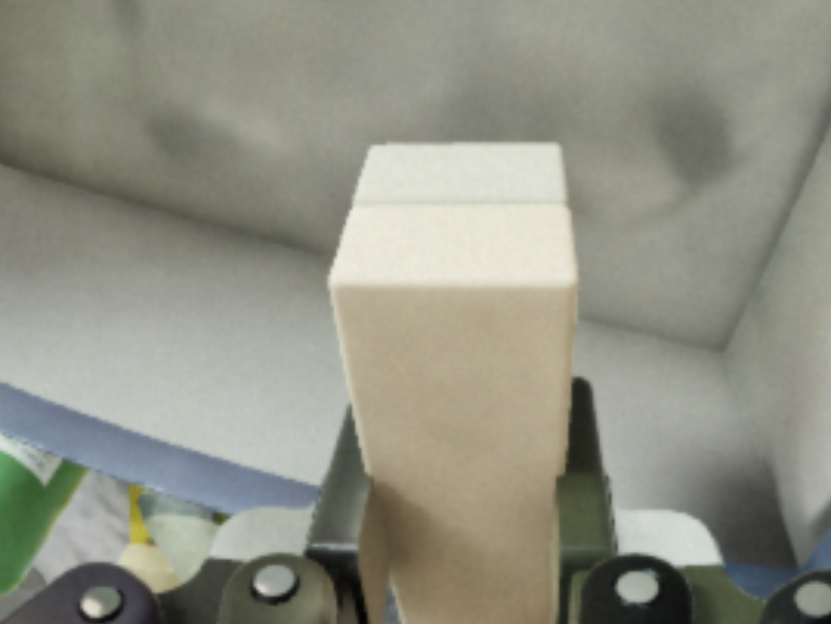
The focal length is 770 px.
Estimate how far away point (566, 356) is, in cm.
8.0
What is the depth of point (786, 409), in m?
0.22
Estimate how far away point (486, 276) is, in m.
0.07
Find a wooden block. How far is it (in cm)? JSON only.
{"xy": [461, 328], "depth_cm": 7.8}
